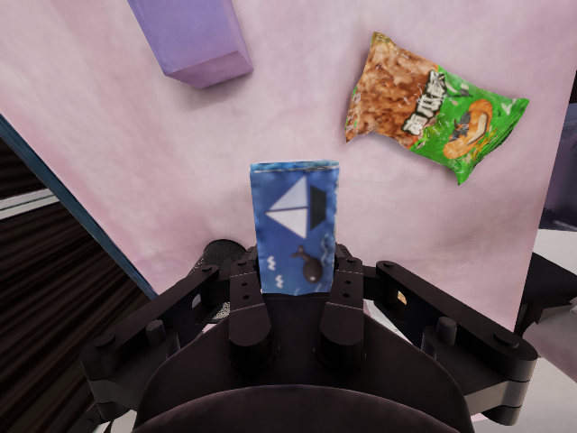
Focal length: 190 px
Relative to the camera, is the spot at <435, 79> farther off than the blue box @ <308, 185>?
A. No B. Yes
B.
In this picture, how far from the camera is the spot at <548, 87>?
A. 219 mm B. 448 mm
A.
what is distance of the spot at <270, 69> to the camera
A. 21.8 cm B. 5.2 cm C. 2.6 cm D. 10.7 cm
A.
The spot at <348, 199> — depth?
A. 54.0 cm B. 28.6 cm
B.
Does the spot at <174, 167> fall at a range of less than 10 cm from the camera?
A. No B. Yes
A.
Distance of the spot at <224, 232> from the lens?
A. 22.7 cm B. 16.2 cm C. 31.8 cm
C.
